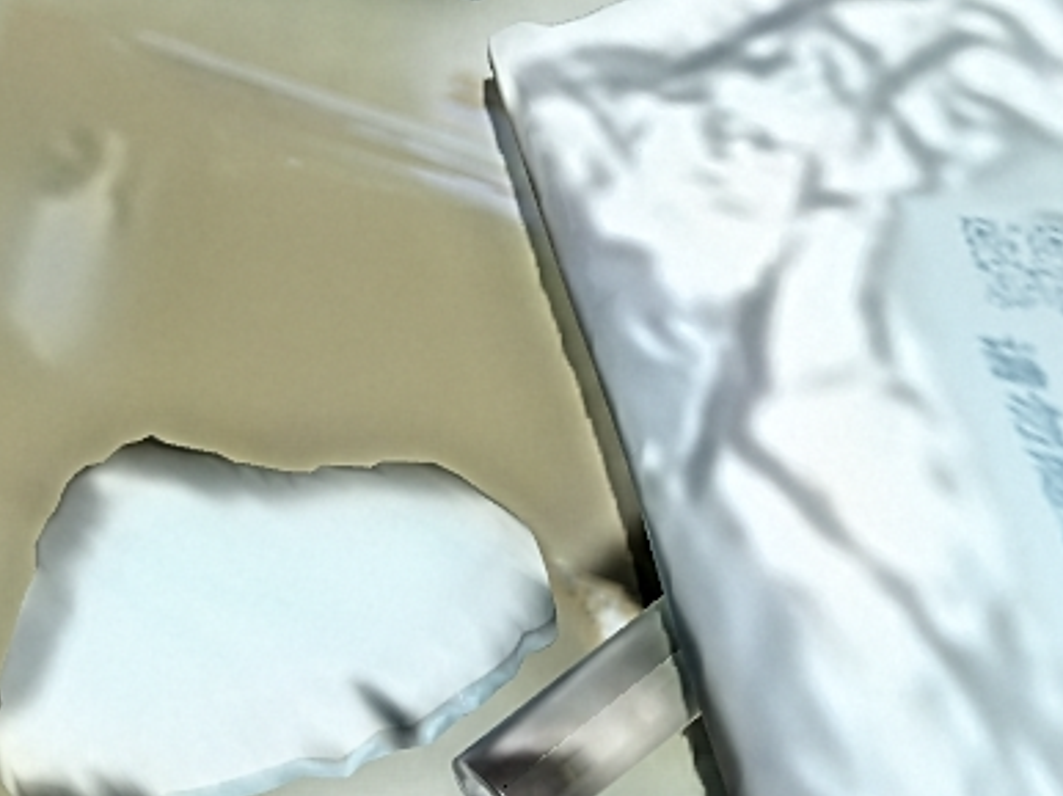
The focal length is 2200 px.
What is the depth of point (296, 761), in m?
0.255
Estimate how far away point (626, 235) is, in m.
0.255
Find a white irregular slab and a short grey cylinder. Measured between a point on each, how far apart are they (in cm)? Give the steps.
White irregular slab: pixel (139, 651), depth ≈ 25.7 cm
Short grey cylinder: pixel (590, 723), depth ≈ 25.4 cm
Gap in the image plane ≈ 5.3 cm
Depth gap = 25.7 - 25.4 = 0.3 cm
Distance = √(gap in the image plane² + depth gap²) = √(5.3² + 0.3²) = 5.3 cm
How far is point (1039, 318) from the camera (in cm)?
23.5
